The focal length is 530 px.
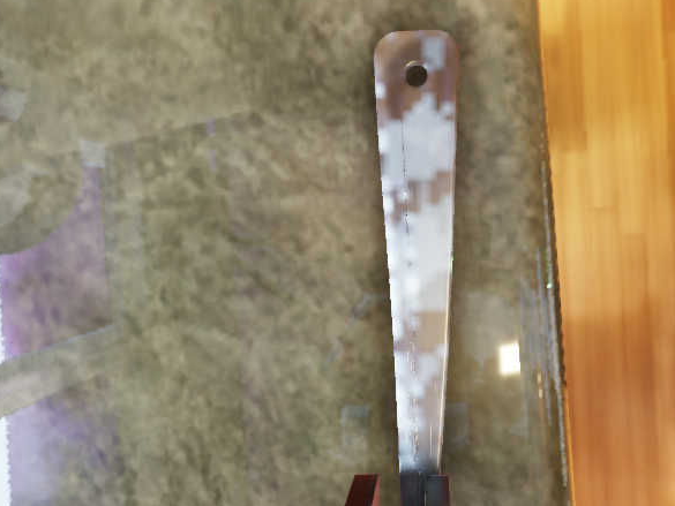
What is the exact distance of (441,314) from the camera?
149mm

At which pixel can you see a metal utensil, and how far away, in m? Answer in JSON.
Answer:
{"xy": [424, 311], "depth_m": 0.150}

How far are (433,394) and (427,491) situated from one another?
0.025m

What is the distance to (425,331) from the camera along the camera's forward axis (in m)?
0.151

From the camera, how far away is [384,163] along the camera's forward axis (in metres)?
0.151

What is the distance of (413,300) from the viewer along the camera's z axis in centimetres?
15.1

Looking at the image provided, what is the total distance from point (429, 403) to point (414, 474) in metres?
0.021

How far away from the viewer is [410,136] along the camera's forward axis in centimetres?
14.9

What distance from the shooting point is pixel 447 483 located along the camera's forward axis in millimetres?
146

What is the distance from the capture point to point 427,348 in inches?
5.94

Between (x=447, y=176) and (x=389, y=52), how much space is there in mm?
40

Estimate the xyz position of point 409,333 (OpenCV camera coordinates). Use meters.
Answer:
(0.023, 0.023, 0.152)

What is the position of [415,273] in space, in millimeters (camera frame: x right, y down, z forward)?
(24, 6, 150)

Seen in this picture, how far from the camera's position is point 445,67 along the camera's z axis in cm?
14.6
